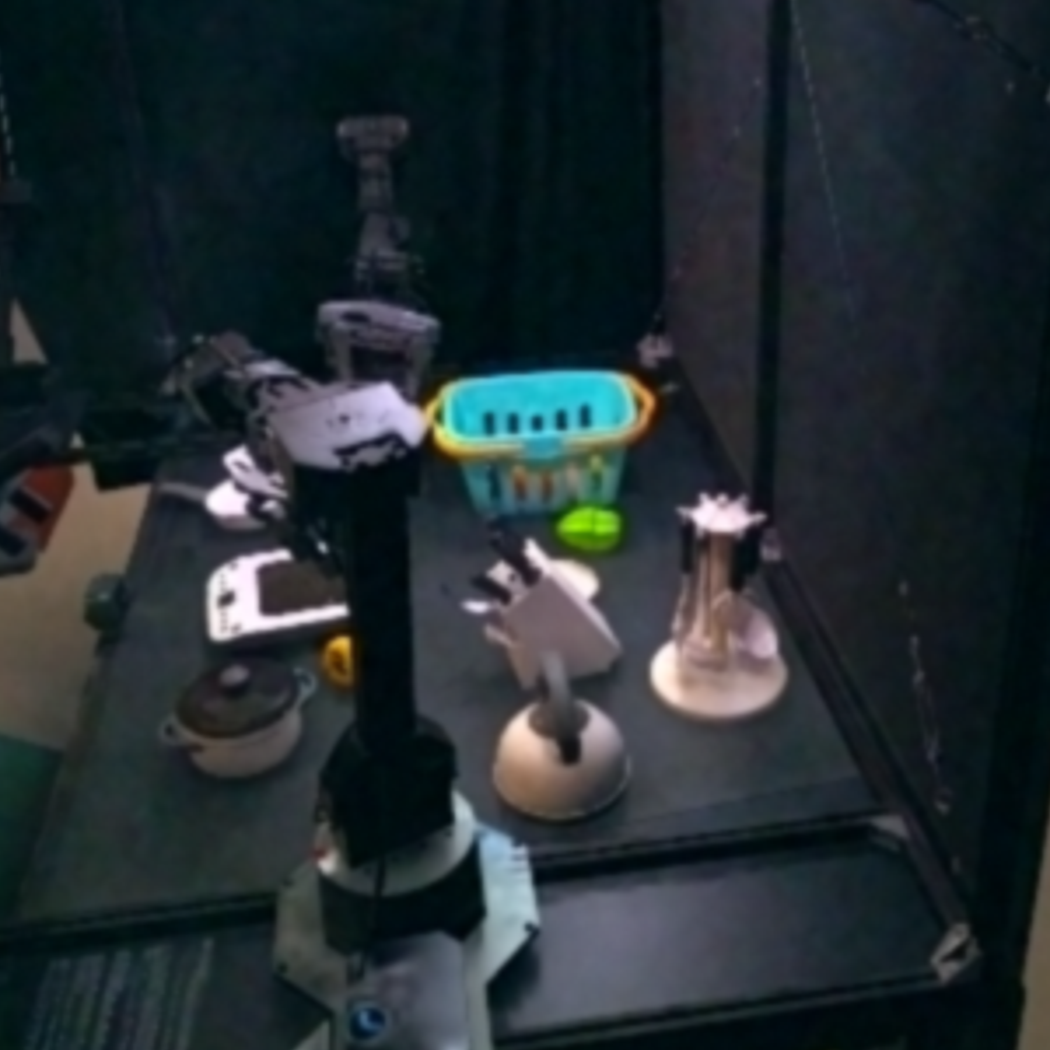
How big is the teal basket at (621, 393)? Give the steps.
Real size ≈ 23.5 cm
Edge pixels: (444, 451), (640, 434)
Size in pixels = √((640 − 444)² + (451 − 434)²) = 197 px
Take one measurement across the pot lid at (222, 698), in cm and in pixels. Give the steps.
Real size ≈ 11.4 cm
Edge pixels: (175, 698), (296, 698)
Size in pixels = 296 − 175 = 121 px
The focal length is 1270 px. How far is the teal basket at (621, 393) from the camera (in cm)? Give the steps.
Distance from the camera = focal length × real size ÷ size in pixels = 1270 × 23.5 ÷ 197 = 151.5 cm
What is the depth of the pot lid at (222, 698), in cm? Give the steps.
Distance from the camera = focal length × real size ÷ size in pixels = 1270 × 11.4 ÷ 121 = 119.7 cm
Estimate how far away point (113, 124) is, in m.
1.78
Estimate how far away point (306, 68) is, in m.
1.80
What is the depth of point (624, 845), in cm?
108.2
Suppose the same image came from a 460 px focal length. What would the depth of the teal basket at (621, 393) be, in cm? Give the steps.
Distance from the camera = focal length × real size ÷ size in pixels = 460 × 23.5 ÷ 197 = 54.9 cm
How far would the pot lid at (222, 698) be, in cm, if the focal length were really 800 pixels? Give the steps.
Distance from the camera = focal length × real size ÷ size in pixels = 800 × 11.4 ÷ 121 = 75.4 cm
